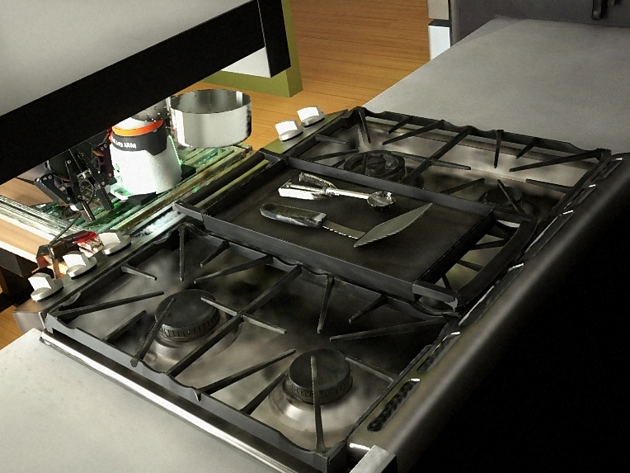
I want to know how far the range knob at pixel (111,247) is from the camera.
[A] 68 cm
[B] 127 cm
[B] 127 cm
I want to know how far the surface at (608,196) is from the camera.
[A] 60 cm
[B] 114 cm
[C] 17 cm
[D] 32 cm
[B] 114 cm
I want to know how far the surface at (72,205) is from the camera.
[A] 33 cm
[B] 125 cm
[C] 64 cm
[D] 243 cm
[B] 125 cm
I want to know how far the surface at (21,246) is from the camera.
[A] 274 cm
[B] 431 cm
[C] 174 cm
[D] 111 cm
[C] 174 cm
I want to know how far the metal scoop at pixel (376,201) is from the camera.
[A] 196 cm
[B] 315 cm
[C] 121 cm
[C] 121 cm
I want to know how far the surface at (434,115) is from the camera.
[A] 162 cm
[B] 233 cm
[A] 162 cm
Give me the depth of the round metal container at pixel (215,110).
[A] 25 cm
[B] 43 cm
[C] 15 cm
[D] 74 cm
[D] 74 cm
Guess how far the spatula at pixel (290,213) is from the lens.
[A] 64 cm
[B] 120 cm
[B] 120 cm
